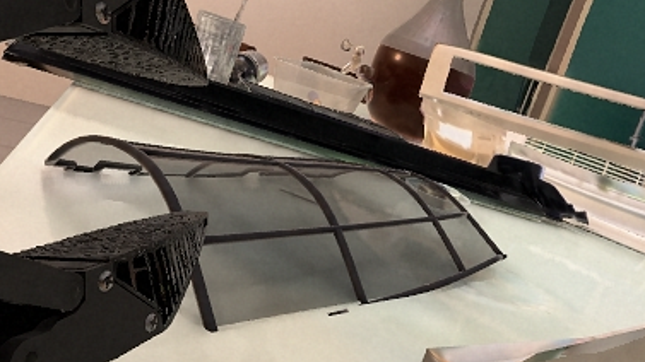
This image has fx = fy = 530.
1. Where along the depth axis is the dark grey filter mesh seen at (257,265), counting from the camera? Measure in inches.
12.0 in
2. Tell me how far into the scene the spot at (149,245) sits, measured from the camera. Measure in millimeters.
149 mm
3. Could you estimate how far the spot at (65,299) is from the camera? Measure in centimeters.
11.9 cm
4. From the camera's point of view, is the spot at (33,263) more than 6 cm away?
Yep
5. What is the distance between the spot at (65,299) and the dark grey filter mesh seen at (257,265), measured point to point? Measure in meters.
0.187 m
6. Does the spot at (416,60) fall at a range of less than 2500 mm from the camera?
Yep
